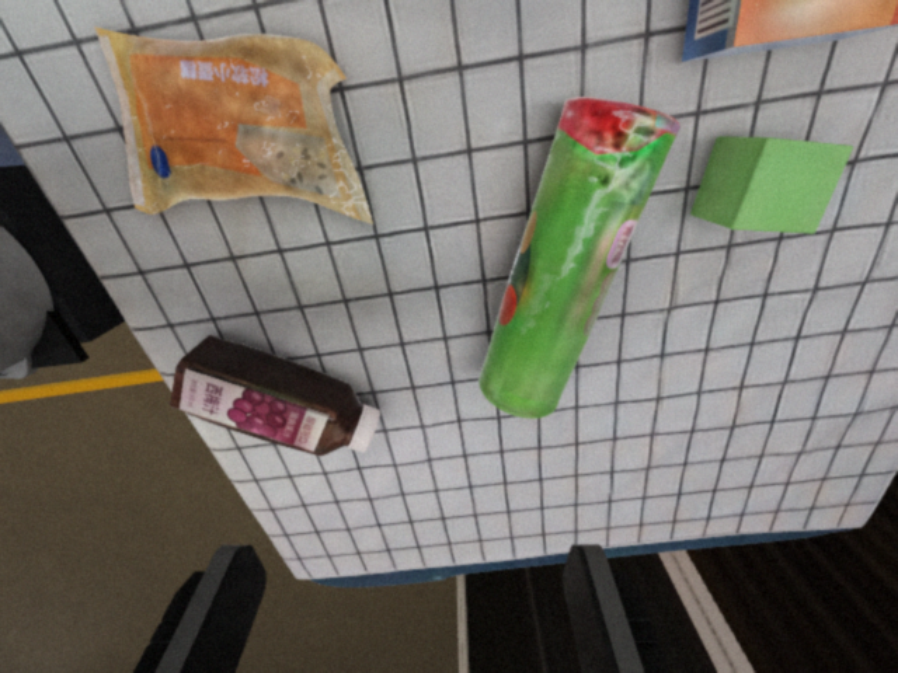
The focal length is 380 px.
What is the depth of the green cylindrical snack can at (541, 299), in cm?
23.3
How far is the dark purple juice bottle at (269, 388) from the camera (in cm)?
30.8
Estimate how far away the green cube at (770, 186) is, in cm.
21.6
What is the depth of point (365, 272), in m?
0.304
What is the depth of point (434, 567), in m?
0.490
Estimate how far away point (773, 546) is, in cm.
68.9
